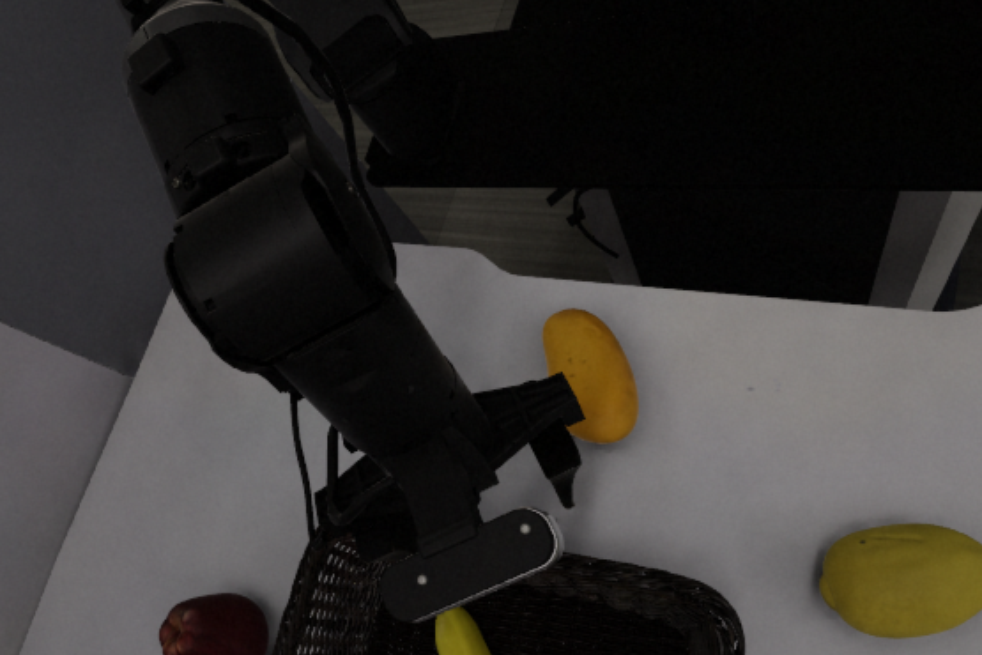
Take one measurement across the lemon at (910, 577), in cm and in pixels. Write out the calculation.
Physical size: about 6.1 cm
Endpoints: (910, 524), (910, 637)
Size in the image = 637 - 524 = 113 px
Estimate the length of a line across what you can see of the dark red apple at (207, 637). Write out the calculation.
Physical size: about 8.6 cm
Endpoints: (159, 637), (268, 637)
Size in the image = 268 - 159 = 109 px
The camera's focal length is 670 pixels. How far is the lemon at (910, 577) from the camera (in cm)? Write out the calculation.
Distance from the camera = focal length * physical size / size in the image = 670 * 6.1 / 113 = 36.2 cm
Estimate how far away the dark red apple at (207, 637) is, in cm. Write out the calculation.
Distance from the camera = focal length * physical size / size in the image = 670 * 8.6 / 109 = 52.9 cm
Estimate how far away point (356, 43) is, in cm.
54.8
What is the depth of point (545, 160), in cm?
60.0
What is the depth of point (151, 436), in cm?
73.0
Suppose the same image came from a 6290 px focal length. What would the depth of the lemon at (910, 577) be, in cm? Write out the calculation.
Distance from the camera = focal length * physical size / size in the image = 6290 * 6.1 / 113 = 339.5 cm
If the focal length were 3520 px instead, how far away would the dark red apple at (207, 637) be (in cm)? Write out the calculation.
Distance from the camera = focal length * physical size / size in the image = 3520 * 8.6 / 109 = 277.7 cm
